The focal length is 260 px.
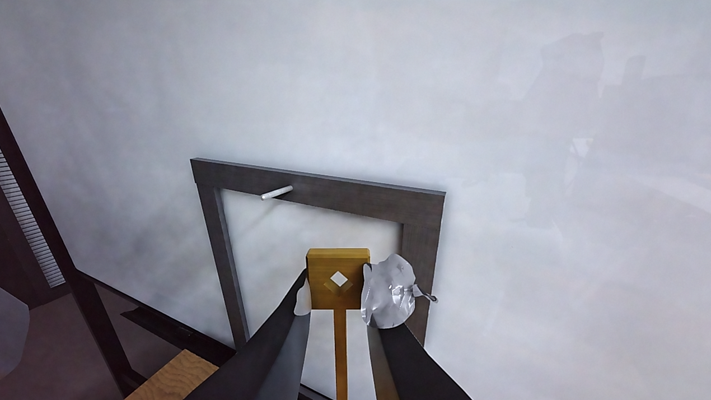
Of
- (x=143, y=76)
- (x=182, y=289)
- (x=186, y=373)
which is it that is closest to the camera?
(x=143, y=76)

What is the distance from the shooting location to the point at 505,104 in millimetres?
173

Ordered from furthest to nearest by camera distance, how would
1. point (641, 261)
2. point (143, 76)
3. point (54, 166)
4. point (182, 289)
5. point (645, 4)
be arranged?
point (54, 166) → point (182, 289) → point (143, 76) → point (641, 261) → point (645, 4)

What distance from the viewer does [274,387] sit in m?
0.067

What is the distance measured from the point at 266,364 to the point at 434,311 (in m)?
0.222

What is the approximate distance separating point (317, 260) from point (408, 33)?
0.172 metres

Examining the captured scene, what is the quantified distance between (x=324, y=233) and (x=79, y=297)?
2.722ft

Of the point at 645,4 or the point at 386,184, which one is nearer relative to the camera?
the point at 645,4

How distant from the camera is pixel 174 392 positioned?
0.342m

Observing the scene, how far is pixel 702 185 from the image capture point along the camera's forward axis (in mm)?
148

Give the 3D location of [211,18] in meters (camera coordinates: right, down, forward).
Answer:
(-0.136, -0.171, 0.244)

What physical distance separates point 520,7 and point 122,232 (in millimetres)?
642

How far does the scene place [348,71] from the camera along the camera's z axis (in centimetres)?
20.8

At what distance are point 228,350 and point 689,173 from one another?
1.913 ft

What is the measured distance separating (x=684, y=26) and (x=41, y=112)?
30.72 inches

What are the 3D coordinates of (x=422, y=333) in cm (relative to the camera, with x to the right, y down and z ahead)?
(6.6, 13.0, 25.4)

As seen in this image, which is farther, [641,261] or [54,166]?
[54,166]

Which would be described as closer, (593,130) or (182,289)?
(593,130)

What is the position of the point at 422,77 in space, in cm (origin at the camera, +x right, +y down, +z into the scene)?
(4.9, -8.9, 18.8)

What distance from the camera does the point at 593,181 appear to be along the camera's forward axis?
0.167 meters

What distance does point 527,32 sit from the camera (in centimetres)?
15.6

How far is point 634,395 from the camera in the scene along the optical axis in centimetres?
20.2

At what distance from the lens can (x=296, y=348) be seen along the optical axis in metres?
0.083
